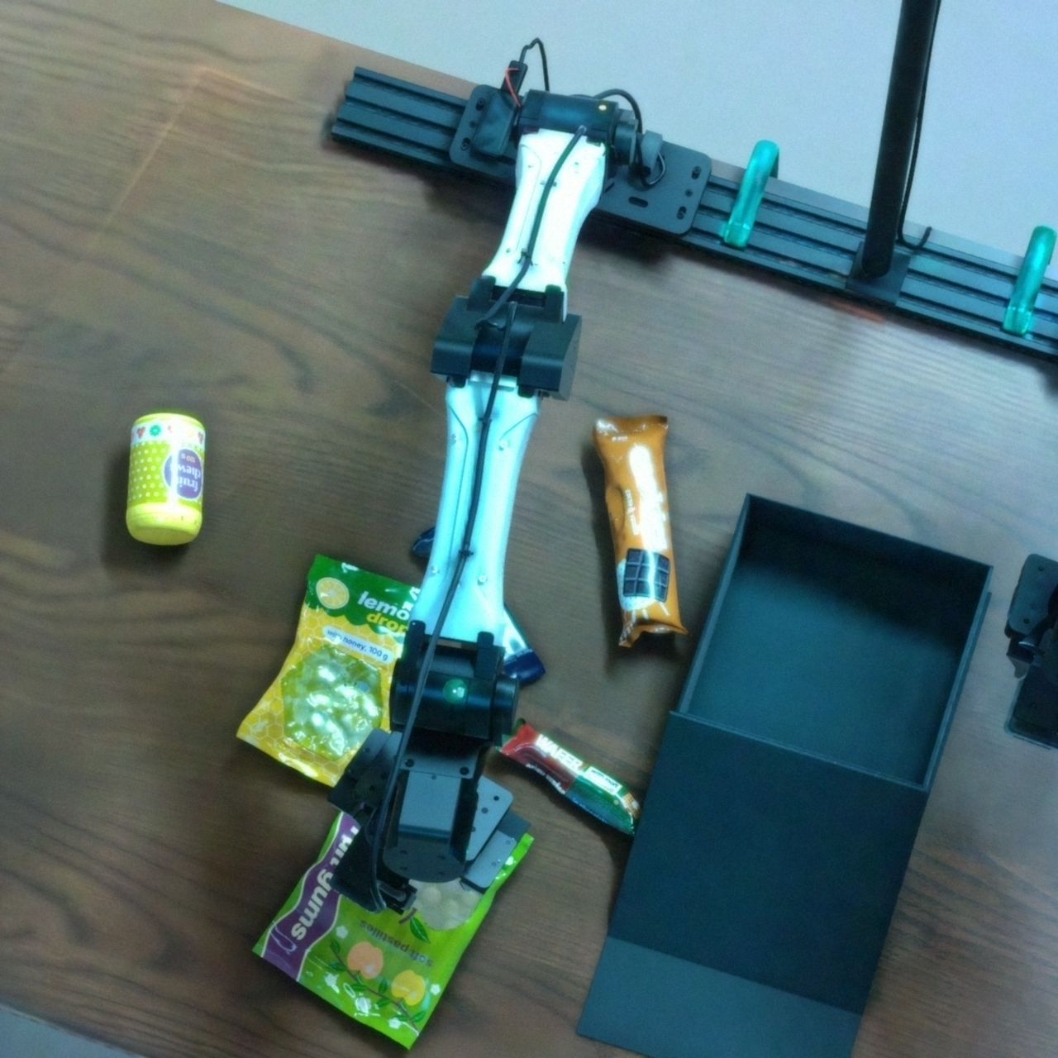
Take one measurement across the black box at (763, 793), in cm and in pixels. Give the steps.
Actual size ≈ 20.1 cm
Edges: (656, 760), (914, 840)
Apparent size = √((914 - 656)² + (840 - 760)²) = 270 px
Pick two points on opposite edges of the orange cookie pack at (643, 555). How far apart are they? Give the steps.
Actual size ≈ 17.5 cm
Edges: (628, 417), (652, 632)
Apparent size = √((652 - 628)² + (632 - 417)²) = 216 px
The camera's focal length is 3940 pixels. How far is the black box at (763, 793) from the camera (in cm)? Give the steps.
Depth = focal length · actual size / apparent size = 3940 · 20.1 / 270 = 293.3 cm
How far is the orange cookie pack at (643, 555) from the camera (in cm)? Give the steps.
Depth = focal length · actual size / apparent size = 3940 · 17.5 / 216 = 319.2 cm
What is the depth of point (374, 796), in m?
2.846
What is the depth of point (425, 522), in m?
3.067
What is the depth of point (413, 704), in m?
2.631
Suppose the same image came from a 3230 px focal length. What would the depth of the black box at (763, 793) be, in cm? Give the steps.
Depth = focal length · actual size / apparent size = 3230 · 20.1 / 270 = 240.5 cm
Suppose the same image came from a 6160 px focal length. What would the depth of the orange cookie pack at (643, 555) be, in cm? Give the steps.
Depth = focal length · actual size / apparent size = 6160 · 17.5 / 216 = 499.1 cm
